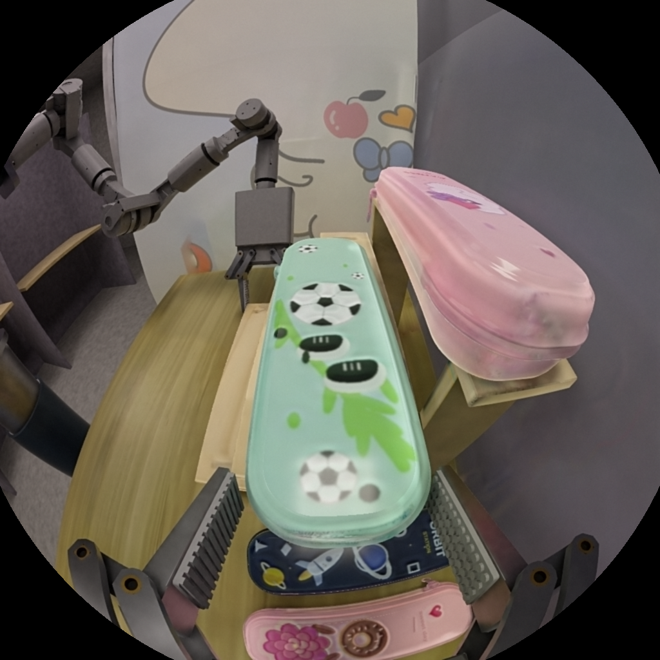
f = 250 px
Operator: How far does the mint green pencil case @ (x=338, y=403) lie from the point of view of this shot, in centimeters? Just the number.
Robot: 9.5
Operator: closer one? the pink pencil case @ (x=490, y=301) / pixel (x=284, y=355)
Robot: pink pencil case @ (x=490, y=301)
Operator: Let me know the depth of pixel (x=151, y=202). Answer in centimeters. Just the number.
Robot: 34.0
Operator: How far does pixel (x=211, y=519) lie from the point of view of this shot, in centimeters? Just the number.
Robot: 5.8
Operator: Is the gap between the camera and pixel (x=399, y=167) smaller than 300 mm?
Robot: Yes.
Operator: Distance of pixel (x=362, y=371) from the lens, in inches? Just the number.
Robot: 4.1
